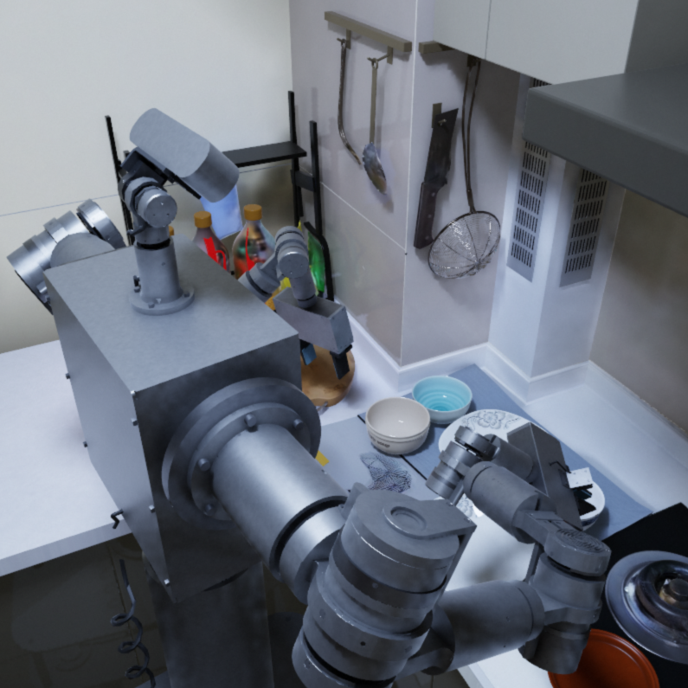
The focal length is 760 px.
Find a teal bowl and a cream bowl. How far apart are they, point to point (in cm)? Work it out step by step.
Teal bowl: at (443, 400), depth ≈ 158.2 cm
Cream bowl: at (389, 424), depth ≈ 152.8 cm
Gap across the image ≈ 12.4 cm
Depth gap = 158.2 − 152.8 = 5.4 cm
Straight-line distance = √(gap across the image² + depth gap²) = √(12.4² + 5.4²) = 13.5 cm
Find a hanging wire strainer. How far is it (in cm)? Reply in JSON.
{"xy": [485, 261], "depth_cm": 146.5}
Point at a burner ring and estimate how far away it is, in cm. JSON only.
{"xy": [661, 613], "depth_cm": 111.5}
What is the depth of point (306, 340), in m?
1.456
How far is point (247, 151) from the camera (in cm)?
171.1
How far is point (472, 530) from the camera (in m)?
0.597
